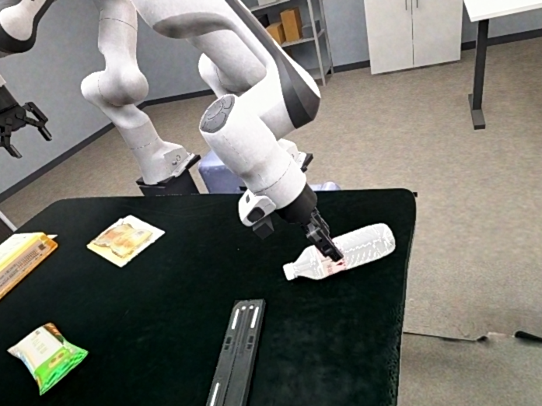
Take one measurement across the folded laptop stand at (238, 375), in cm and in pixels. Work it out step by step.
True size ≈ 6.5 cm
Edge pixels: (216, 369), (251, 380)
Apparent size = √((251 − 216)² + (380 − 369)²) = 37 px
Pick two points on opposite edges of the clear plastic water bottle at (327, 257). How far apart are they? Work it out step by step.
True size ≈ 21.2 cm
Edge pixels: (291, 270), (392, 235)
Apparent size = √((392 − 291)² + (270 − 235)²) = 107 px
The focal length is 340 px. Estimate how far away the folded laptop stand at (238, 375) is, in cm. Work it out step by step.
Distance from the camera = focal length × true size ÷ apparent size = 340 × 6.5 ÷ 37 = 59.7 cm
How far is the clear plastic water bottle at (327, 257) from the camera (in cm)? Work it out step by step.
Distance from the camera = focal length × true size ÷ apparent size = 340 × 21.2 ÷ 107 = 67.4 cm
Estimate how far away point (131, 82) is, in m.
1.036
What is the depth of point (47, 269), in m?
1.002
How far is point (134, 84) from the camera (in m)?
1.042
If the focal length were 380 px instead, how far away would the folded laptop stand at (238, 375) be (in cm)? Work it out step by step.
Distance from the camera = focal length × true size ÷ apparent size = 380 × 6.5 ÷ 37 = 66.8 cm
